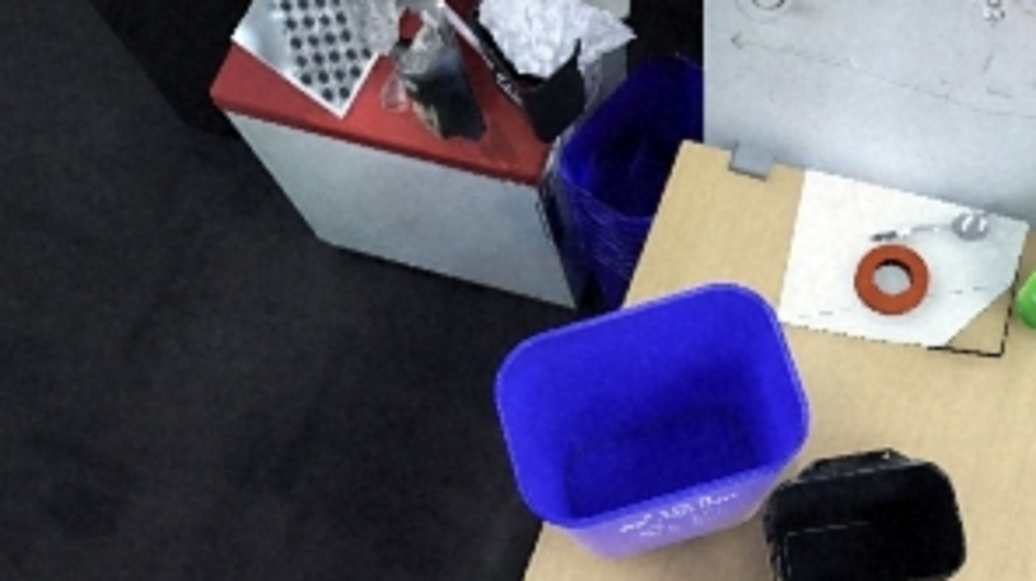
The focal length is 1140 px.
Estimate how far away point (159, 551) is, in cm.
219.0
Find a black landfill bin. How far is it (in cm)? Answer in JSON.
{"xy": [890, 533], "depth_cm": 130.7}
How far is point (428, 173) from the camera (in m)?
1.850
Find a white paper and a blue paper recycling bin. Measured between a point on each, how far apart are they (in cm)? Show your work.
White paper: at (978, 267), depth ~ 144.9 cm
Blue paper recycling bin: at (638, 474), depth ~ 139.7 cm
Gap across the image ~ 50.4 cm
Depth gap = 144.9 - 139.7 = 5.2 cm
Straight-line distance = sqrt(gap across the image**2 + depth gap**2) = sqrt(50.4**2 + 5.2**2) = 50.7 cm
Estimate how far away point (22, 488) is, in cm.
224.7
